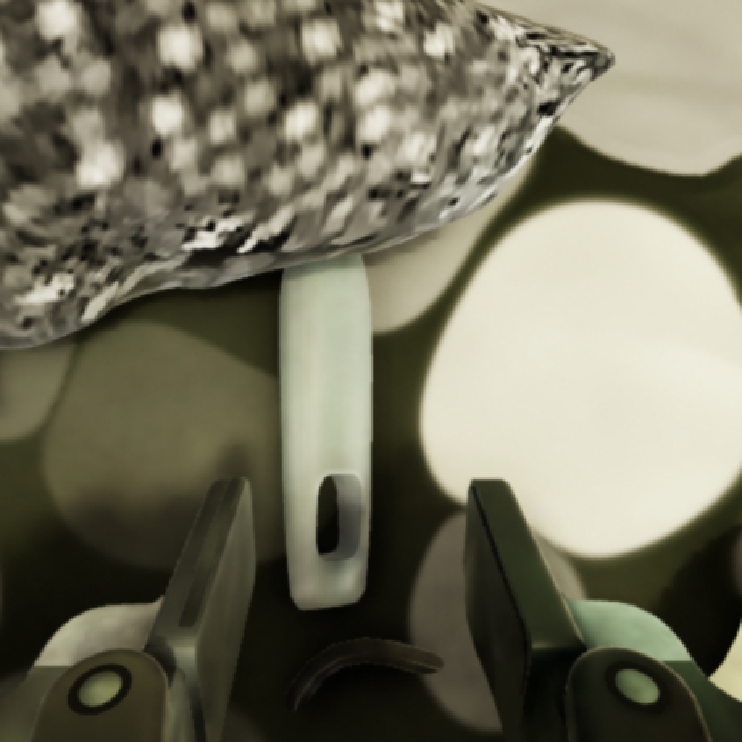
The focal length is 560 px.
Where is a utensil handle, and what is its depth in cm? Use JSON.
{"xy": [323, 436], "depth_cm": 13.5}
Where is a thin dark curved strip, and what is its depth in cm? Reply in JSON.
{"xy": [383, 654], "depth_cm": 12.9}
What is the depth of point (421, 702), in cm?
12.6
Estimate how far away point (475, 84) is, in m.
0.096
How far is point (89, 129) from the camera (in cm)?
7.9
